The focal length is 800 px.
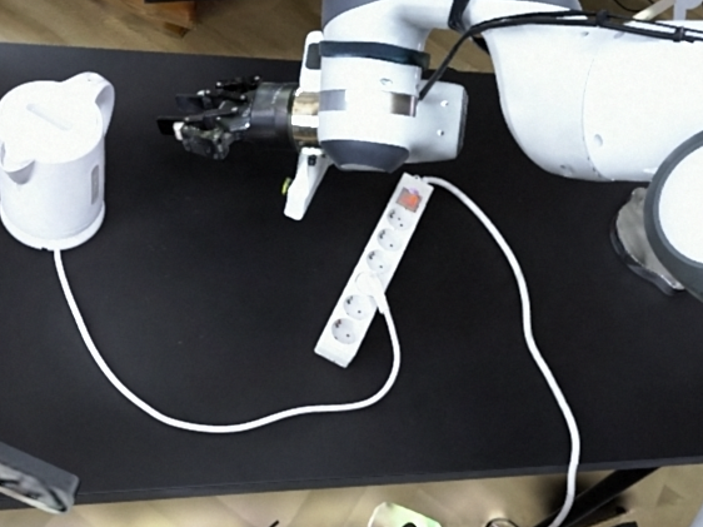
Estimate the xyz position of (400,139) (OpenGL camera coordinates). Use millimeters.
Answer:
(44, 115, -773)

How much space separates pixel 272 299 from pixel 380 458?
0.256 meters

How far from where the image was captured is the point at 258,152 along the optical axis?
3.958ft

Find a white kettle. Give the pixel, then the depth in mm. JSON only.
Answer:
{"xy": [53, 172], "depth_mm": 899}

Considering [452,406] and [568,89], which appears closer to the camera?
[568,89]

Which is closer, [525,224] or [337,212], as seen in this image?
[337,212]

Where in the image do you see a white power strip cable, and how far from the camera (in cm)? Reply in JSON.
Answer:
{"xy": [528, 336], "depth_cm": 116.5}

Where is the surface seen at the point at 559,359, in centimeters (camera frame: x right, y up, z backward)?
(29.3, -13.9, -116.8)

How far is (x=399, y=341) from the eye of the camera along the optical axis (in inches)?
43.51

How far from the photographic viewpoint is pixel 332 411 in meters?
1.019

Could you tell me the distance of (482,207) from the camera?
50.31 inches

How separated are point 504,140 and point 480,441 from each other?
1.763 feet

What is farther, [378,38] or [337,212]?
[337,212]

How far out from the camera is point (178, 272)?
3.473ft

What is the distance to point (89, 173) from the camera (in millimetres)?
938

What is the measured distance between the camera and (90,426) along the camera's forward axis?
2.998ft

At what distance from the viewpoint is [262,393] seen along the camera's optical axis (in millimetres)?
1003

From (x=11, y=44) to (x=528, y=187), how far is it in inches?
32.67

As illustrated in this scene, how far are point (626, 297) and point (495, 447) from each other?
1.171ft
